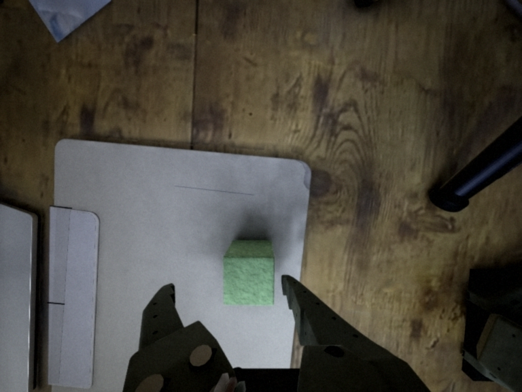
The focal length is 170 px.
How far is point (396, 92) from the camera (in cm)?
14.3
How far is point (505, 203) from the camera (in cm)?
14.8
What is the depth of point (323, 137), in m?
0.147
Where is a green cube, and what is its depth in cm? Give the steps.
Pixel: (238, 264)
Edge pixels: (222, 272), (274, 272)
Apparent span = 274 - 222 = 52 px
Real span: about 3.4 cm
Distance = focal length * real span / apparent span = 170 * 3.4 / 52 = 11.1 cm
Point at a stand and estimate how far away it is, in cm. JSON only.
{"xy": [508, 145], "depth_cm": 10.0}
